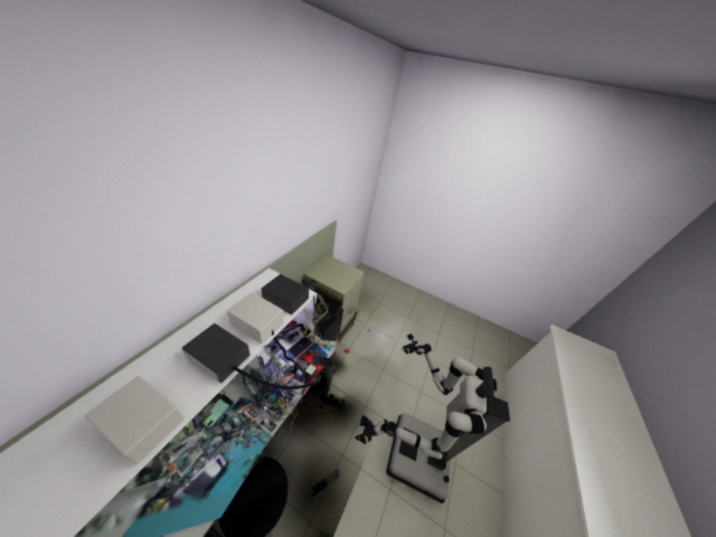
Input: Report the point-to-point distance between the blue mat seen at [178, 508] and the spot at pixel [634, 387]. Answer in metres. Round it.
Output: around 3.3m
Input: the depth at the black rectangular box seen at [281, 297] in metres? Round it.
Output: around 1.6m
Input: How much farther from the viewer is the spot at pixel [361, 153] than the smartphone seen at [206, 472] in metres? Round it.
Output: around 1.3m
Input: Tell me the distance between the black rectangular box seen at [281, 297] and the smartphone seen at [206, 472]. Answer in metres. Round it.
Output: around 1.0m
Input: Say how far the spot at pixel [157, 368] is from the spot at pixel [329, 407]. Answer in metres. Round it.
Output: around 1.6m
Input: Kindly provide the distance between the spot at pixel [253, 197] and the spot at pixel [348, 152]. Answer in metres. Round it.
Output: around 1.2m
